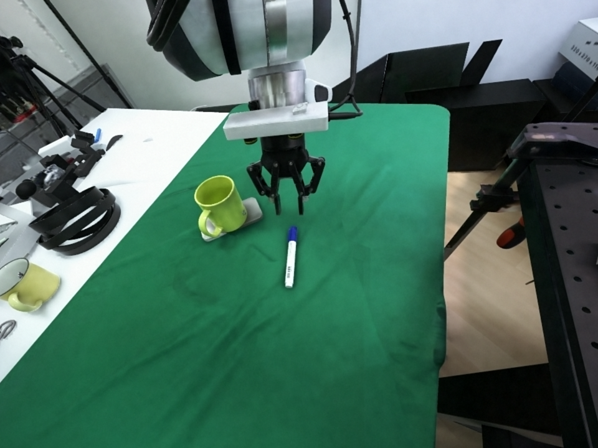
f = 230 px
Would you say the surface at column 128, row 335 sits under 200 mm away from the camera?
Nope
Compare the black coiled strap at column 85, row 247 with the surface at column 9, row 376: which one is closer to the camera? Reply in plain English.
It's the surface at column 9, row 376.
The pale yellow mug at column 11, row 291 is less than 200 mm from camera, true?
Nope
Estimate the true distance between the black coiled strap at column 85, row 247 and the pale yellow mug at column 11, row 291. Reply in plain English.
Somewhere around 162 mm.
